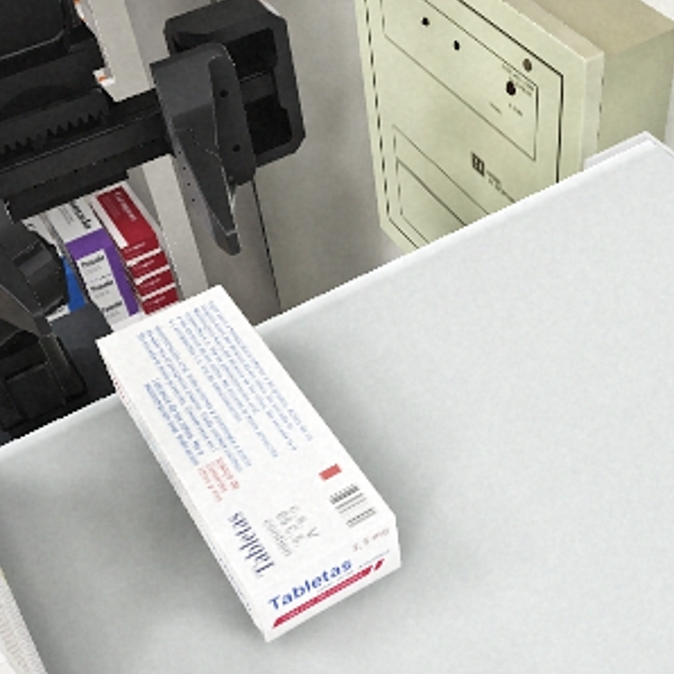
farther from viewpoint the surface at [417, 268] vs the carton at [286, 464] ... the surface at [417, 268]
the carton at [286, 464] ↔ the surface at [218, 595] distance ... 0.04 metres
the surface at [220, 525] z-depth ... 0.28 metres
